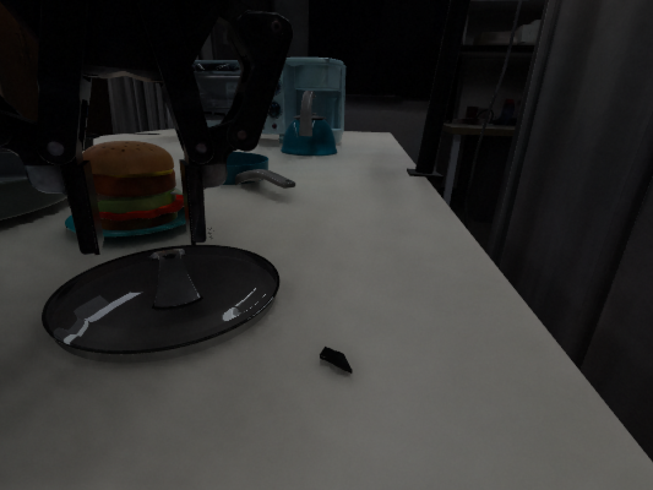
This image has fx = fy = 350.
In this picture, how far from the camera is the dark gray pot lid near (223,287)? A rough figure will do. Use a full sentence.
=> Looking through the camera, the dark gray pot lid near (223,287) is about 17 centimetres away.
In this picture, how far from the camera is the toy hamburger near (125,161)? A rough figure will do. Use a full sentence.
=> Looking through the camera, the toy hamburger near (125,161) is about 24 centimetres away.
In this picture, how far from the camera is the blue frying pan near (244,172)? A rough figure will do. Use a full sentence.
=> Looking through the camera, the blue frying pan near (244,172) is about 43 centimetres away.
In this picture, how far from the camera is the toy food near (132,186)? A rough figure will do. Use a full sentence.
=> Looking through the camera, the toy food near (132,186) is about 25 centimetres away.
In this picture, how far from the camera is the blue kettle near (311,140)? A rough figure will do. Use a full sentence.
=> Looking through the camera, the blue kettle near (311,140) is about 72 centimetres away.
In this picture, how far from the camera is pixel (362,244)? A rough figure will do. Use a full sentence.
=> Looking through the camera, pixel (362,244) is about 26 centimetres away.
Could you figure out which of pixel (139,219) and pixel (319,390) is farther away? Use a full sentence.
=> As for pixel (139,219) and pixel (319,390), the farther away is pixel (139,219).
